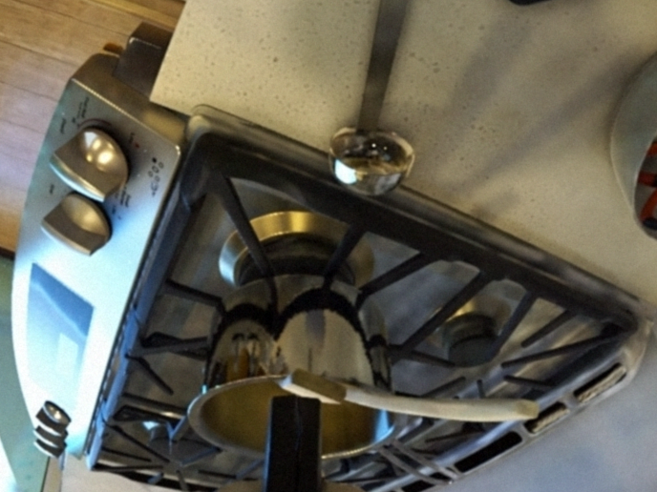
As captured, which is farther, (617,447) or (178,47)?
(617,447)

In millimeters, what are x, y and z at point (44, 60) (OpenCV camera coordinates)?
(-796, -521, 1152)

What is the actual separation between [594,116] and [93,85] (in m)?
0.380

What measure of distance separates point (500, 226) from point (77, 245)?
0.359 meters

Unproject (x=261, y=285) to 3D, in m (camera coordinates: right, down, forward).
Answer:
(-0.051, 0.030, 0.372)

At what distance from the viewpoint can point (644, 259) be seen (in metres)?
0.474

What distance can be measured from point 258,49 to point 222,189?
0.317ft

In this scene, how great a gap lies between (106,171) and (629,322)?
54.7cm

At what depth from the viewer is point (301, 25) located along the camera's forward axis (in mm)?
288

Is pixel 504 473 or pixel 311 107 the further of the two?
pixel 504 473

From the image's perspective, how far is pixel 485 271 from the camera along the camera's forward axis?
0.398 meters

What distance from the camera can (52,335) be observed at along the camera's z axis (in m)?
0.515

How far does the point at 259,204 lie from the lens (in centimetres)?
43.5

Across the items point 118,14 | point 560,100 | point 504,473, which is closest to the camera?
point 560,100

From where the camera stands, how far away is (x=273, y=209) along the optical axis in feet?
1.444

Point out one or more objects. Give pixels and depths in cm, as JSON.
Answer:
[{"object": "range knob", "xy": [77, 231], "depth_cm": 35.5}, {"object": "stovetop", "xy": [126, 376], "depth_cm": 50.6}, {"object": "gas stove", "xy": [206, 155], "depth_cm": 30.8}, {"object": "steel ladle", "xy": [388, 162], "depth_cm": 35.0}, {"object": "wooden utensil", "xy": [302, 383], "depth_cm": 19.1}]

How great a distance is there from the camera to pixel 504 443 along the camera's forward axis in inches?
26.17

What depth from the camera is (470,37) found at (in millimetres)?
297
